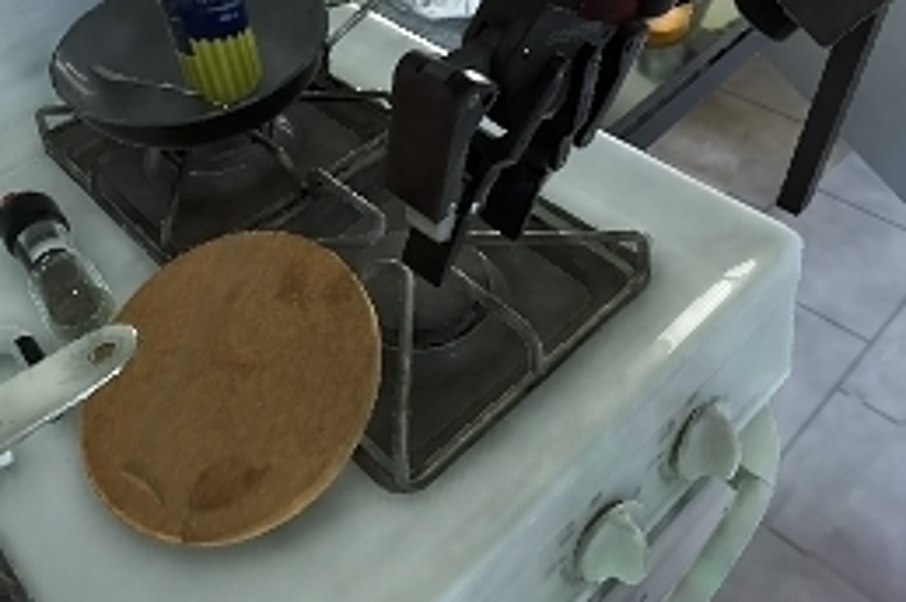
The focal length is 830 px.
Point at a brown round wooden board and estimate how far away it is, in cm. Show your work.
Position in the image: (211, 442)
Opposite edges: (172, 545), (293, 234)
Span in pixels = sqrt((293 - 172)^2 + (545 - 234)^2) = 334 px
Real span ≈ 18.0 cm
Depth = focal length * real span / span in pixels = 830 * 18.0 / 334 = 44.7 cm
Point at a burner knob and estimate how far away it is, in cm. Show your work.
Position in the image: (624, 519)
Opposite edges: (578, 542), (647, 542)
Span in pixels = 647 - 578 = 69 px
Real span ≈ 3.6 cm
Depth = focal length * real span / span in pixels = 830 * 3.6 / 69 = 43.3 cm
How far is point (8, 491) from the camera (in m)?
0.46
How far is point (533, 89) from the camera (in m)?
0.29
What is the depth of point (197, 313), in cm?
47.9
